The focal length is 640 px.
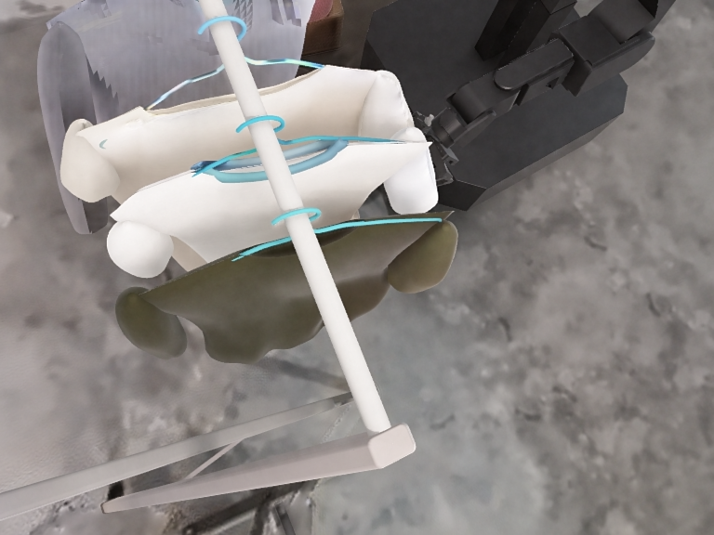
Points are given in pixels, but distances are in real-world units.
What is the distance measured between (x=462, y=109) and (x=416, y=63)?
78.1 centimetres

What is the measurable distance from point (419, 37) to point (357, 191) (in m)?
1.159

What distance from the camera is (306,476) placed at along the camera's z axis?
0.620m

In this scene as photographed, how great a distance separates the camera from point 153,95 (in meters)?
0.965

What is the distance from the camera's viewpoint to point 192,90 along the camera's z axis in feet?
3.253

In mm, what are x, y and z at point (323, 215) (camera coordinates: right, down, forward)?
(-46, -72, 873)

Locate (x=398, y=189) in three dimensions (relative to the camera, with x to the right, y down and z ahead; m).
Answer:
(0.054, -0.102, 0.838)

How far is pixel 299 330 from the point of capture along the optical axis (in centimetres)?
114.3

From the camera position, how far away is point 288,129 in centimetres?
81.2

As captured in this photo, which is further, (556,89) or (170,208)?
(556,89)

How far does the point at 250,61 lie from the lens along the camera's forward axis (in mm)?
669

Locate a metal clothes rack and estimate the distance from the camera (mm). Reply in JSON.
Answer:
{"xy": [321, 462], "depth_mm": 587}

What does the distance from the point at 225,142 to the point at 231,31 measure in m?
0.222

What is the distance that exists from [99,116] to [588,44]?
2.689ft

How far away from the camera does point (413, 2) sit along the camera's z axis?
1835 millimetres

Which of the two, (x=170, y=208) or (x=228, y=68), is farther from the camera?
(x=170, y=208)

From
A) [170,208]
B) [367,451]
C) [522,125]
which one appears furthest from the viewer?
[522,125]

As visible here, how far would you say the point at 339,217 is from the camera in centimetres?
92.3
